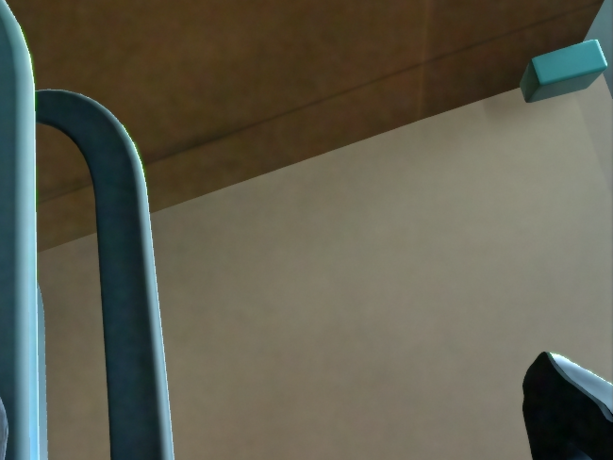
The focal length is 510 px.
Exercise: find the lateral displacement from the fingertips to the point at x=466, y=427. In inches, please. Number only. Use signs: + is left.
-7.5
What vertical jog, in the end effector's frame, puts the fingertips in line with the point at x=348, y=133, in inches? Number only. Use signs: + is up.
-3.2
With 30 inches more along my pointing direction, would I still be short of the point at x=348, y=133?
Nope.
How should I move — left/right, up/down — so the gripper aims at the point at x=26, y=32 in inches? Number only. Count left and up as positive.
[5.0, 1.4]
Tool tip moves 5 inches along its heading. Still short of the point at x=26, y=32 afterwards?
Yep.
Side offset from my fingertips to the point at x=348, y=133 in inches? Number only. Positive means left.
-4.0
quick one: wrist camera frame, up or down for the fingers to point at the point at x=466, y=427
down
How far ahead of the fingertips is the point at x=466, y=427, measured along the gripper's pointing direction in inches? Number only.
9.4
